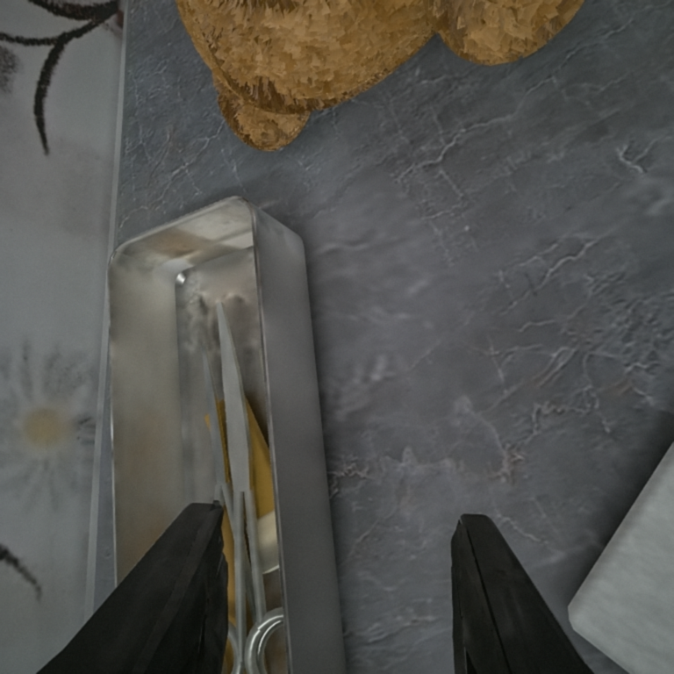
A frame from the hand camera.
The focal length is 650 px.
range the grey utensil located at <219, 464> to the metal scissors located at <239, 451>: 10 mm
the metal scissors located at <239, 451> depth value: 229 mm
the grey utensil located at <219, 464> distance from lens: 233 mm
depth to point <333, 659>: 202 mm
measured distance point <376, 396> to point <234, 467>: 56 mm
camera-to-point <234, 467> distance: 228 mm
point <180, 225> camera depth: 234 mm
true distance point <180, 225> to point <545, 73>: 132 mm
